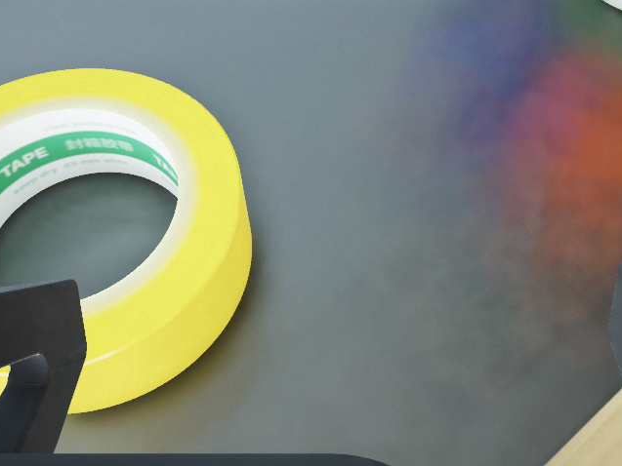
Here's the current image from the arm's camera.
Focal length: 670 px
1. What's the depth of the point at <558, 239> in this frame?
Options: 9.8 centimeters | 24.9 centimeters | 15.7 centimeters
24.9 centimeters
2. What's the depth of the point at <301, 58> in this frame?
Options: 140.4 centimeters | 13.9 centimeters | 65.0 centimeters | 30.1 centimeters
30.1 centimeters
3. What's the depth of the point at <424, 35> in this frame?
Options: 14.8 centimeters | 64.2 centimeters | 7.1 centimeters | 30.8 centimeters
30.8 centimeters
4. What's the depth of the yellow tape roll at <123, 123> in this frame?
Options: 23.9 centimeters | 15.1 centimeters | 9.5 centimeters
23.9 centimeters
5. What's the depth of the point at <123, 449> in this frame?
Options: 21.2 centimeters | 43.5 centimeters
21.2 centimeters
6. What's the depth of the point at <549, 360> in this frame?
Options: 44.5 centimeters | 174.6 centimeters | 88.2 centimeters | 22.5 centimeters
22.5 centimeters
